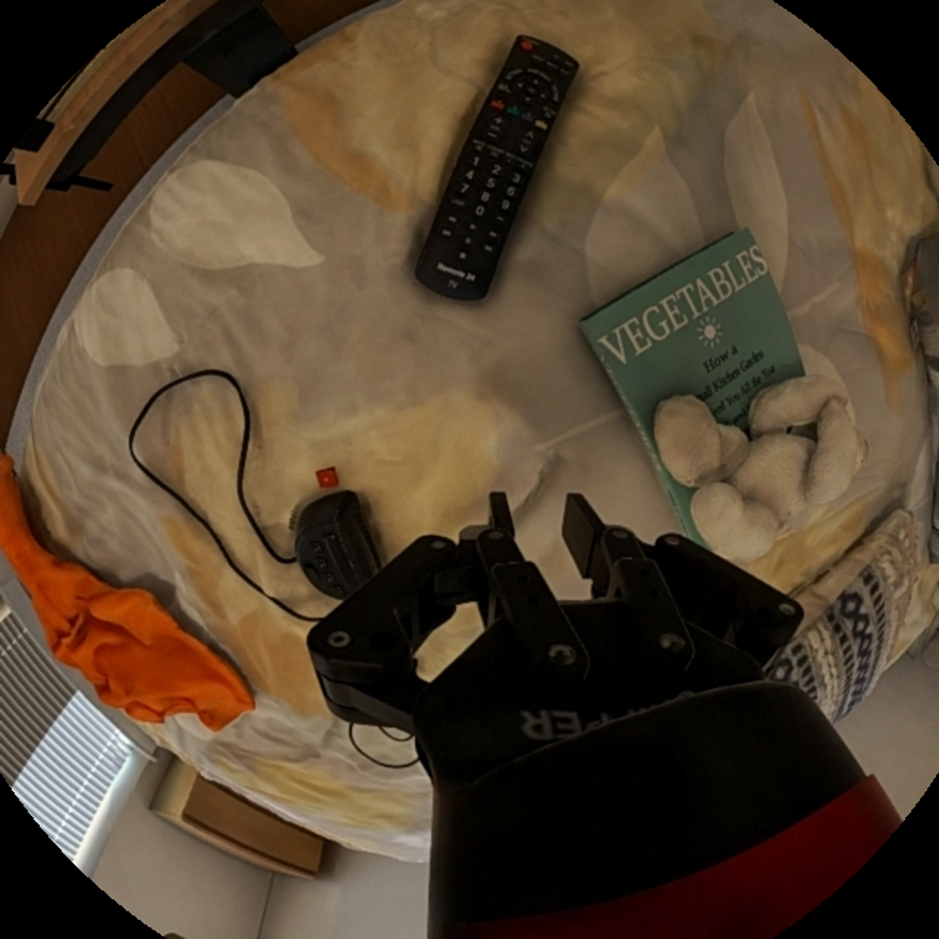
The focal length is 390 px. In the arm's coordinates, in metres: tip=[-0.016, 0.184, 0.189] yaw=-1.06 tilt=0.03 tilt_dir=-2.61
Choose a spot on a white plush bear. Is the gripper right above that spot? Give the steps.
White plush bear: pixel (772, 486)
Going straight down, the gripper lands at: (507, 438)
Offset right in the picture ≈ 0.174 m
Offset up in the picture ≈ 0.001 m
Picture right, in the arm's axes = (cos(yaw), sin(yaw)) = (cos(-1.06), sin(-1.06)) = (0.489, -0.872)
Picture up, in the arm's axes = (-sin(yaw), cos(yaw)) = (0.872, 0.489)
Move = offset right × picture right + offset up × picture up = 0.174 × (0.489, -0.872) + 0.001 × (0.872, 0.489) = (0.086, -0.151) m
Target = tip + move = (-0.016, 0.184) + (0.086, -0.151) = (0.070, 0.033) m
Length of the move = √(0.086² + (-0.151)²) = 0.174 m
Lined up (within 0.02 m)? 0.174 ≥ 0.02, so no
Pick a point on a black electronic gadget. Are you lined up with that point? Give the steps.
Black electronic gadget: pixel (330, 575)
Going straight down, the gripper lands at: (507, 438)
Offset right in the picture ≈ -0.138 m
Offset up in the picture ≈ -0.114 m
Picture right, in the arm's axes = (cos(yaw), sin(yaw)) = (cos(-1.06), sin(-1.06)) = (0.489, -0.872)
Picture up, in the arm's axes = (-sin(yaw), cos(yaw)) = (0.872, 0.489)
Move = offset right × picture right + offset up × picture up = -0.138 × (0.489, -0.872) + (-0.114) × (0.872, 0.489) = (-0.167, 0.065) m
Target = tip + move = (-0.016, 0.184) + (-0.167, 0.065) = (-0.183, 0.249) m
Length of the move = √((-0.167)² + 0.065²) = 0.179 m
Lined up (within 0.02 m)? 0.179 ≥ 0.02, so no
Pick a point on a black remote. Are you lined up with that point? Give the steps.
Black remote: pixel (534, 107)
Going straight down, the gripper lands at: (507, 438)
Offset right in the picture ≈ 0.009 m
Offset up in the picture ≈ 0.239 m
Picture right, in the arm's axes = (cos(yaw), sin(yaw)) = (cos(-1.06), sin(-1.06)) = (0.489, -0.872)
Picture up, in the arm's axes = (-sin(yaw), cos(yaw)) = (0.872, 0.489)
Move = offset right × picture right + offset up × picture up = 0.009 × (0.489, -0.872) + 0.239 × (0.872, 0.489) = (0.213, 0.109) m
Target = tip + move = (-0.016, 0.184) + (0.213, 0.109) = (0.197, 0.293) m
Length of the move = √(0.213² + 0.109²) = 0.239 m
Lined up (within 0.02 m)? 0.239 ≥ 0.02, so no
